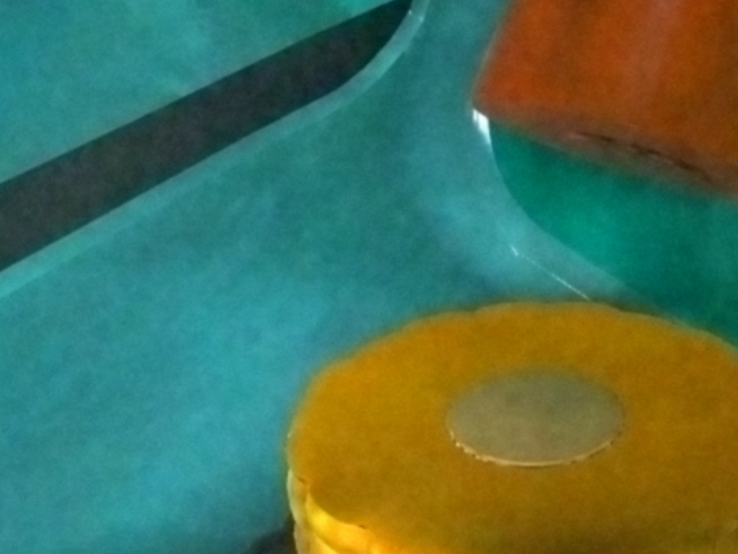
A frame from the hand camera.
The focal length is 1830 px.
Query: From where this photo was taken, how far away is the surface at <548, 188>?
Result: 20.6 cm
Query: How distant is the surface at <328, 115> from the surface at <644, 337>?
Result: 5.2 cm
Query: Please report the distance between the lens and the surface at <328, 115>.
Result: 18.6 cm
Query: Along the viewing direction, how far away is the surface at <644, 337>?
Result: 14.8 cm
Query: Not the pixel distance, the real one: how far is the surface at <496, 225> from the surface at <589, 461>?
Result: 8.0 cm
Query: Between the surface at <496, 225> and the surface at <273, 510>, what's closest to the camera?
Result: the surface at <273, 510>
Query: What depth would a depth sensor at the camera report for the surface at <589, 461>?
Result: 13.2 cm
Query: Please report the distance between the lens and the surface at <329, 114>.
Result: 18.7 cm
